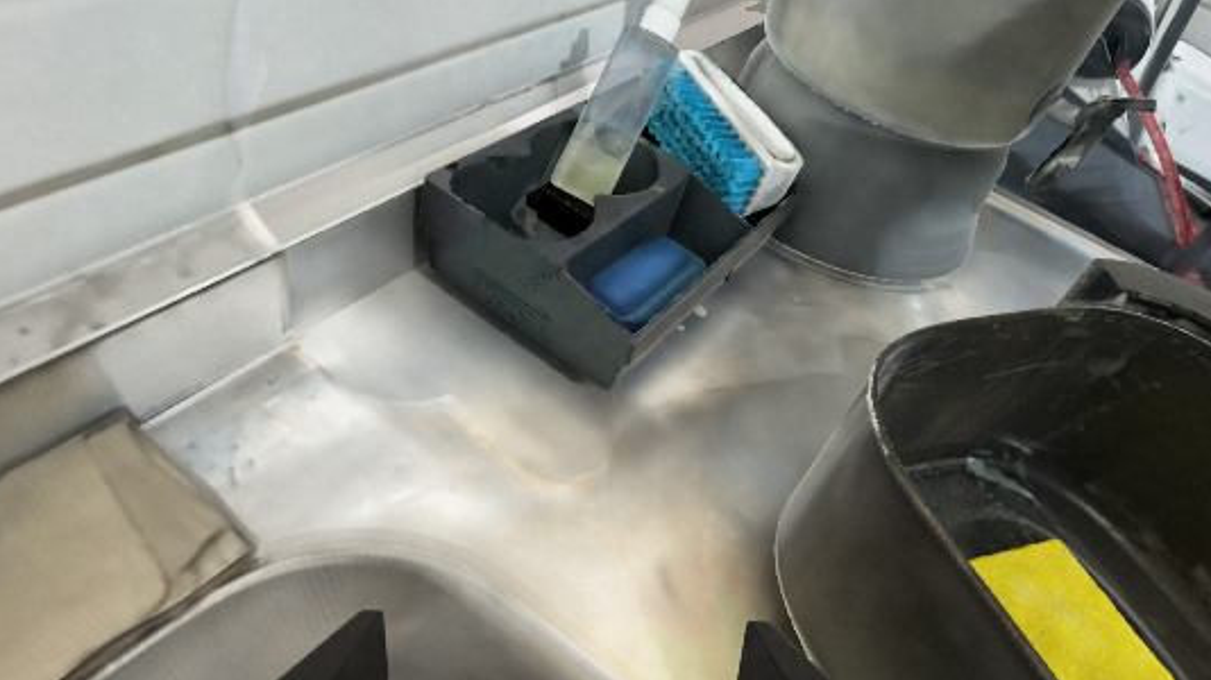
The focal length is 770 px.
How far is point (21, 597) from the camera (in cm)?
28.2
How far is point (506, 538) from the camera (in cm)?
35.2
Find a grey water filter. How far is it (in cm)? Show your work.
Position in the image: (871, 60)
Edges: (766, 12), (1101, 136)
Size in pixels = √((1101 − 766)² + (136 − 12)²) = 357 px
Actual size ≈ 23.3 cm
Depth = focal length × actual size ÷ size in pixels = 770 × 23.3 ÷ 357 = 50.3 cm
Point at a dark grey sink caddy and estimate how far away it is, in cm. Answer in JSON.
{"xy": [522, 230], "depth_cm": 49.8}
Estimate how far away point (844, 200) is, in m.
0.541
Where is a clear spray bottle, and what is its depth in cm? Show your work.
Position in the image: (606, 157)
Edges: (573, 196), (655, 34)
Size in pixels = √((655 − 573)² + (196 − 34)²) = 182 px
Actual size ≈ 10.9 cm
Depth = focal length × actual size ÷ size in pixels = 770 × 10.9 ÷ 182 = 46.1 cm
